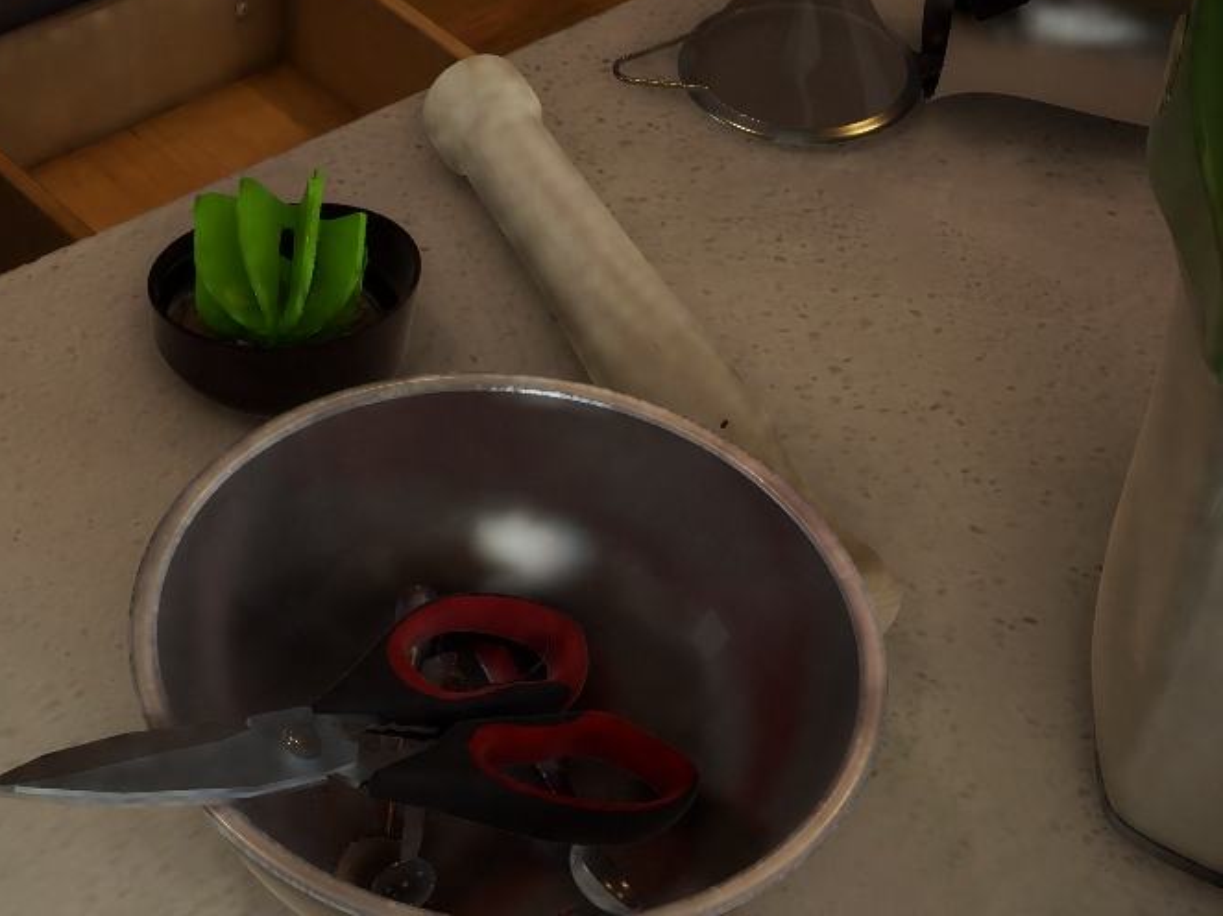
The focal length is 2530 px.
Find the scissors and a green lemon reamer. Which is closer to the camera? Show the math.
Scissors: at (287, 748), depth ~ 63.2 cm
Green lemon reamer: at (246, 220), depth ~ 80.5 cm
Comparison: 63.2 < 80.5
Answer: scissors
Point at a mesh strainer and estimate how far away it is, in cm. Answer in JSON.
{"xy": [789, 78], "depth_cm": 95.9}
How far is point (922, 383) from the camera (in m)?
0.867
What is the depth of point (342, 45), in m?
1.446
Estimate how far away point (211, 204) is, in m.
0.827
